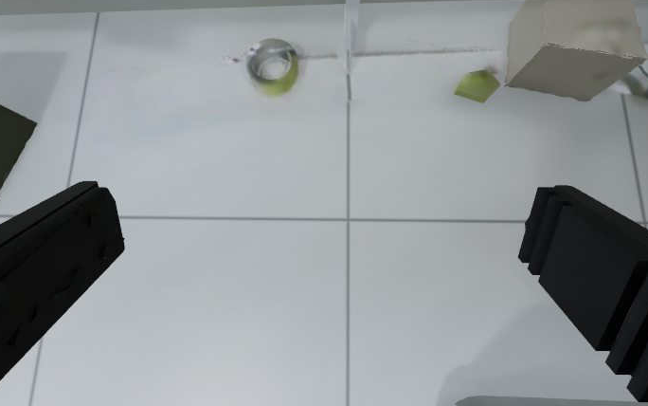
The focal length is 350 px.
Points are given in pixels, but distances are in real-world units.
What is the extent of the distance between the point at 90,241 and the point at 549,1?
83.0 cm

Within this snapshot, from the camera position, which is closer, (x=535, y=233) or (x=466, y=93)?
(x=535, y=233)

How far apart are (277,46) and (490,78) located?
462 millimetres

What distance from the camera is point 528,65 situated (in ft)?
2.254

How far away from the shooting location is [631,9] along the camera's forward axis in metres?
0.631

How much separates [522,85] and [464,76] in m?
0.129

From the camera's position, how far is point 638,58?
611mm

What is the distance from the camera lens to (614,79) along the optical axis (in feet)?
2.206

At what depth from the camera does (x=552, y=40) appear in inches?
24.60

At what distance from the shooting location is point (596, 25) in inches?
24.58

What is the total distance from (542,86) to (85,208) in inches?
34.82

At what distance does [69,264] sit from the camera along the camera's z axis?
5.8 cm

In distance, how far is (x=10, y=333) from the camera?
4.8 centimetres

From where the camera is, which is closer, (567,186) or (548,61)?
(567,186)

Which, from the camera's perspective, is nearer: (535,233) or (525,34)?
(535,233)

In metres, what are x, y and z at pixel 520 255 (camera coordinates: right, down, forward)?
(0.041, 0.011, 0.072)

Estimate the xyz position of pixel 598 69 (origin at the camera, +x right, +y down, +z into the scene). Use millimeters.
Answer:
(521, -253, 657)
